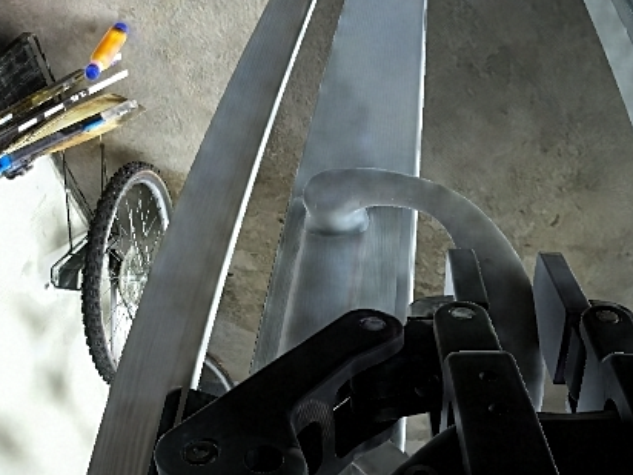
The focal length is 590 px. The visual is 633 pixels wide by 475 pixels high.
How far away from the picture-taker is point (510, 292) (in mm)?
160

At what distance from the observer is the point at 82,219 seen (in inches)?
76.26

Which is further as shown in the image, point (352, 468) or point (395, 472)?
point (352, 468)

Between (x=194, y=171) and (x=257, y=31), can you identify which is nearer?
(x=194, y=171)

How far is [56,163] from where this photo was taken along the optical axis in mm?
1783

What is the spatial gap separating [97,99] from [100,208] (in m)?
0.337

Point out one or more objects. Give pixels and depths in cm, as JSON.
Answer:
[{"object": "orange cylindrical container", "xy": [111, 39], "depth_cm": 132.6}]

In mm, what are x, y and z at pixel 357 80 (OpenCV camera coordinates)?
(21, -88, 321)

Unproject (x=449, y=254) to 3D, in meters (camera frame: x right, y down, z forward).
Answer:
(0.036, 0.005, 0.158)

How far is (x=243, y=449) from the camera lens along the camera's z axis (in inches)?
3.26

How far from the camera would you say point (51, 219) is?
5.766 ft

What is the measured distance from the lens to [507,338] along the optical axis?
0.492 ft

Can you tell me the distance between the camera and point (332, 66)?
13.13 inches

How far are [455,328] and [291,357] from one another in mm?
34

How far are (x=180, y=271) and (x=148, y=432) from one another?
0.110 m

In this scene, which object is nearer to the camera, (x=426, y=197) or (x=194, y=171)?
(x=426, y=197)

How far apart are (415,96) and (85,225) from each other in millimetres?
1862

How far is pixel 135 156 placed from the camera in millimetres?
1740
